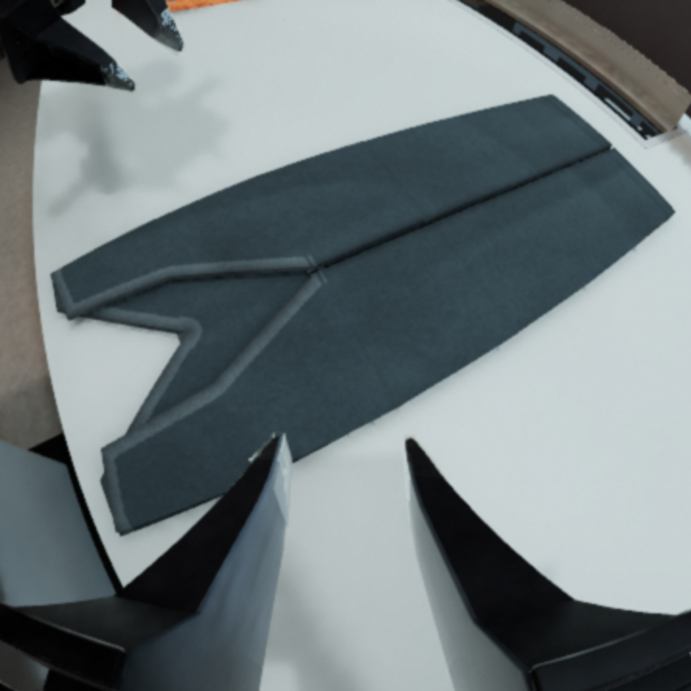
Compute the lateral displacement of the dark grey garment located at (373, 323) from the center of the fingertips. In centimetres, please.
right 1 centimetre
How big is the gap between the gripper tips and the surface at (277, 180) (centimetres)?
19 centimetres
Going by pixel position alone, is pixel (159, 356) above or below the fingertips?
above
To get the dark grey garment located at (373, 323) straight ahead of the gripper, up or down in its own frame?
down
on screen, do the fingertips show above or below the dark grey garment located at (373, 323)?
below
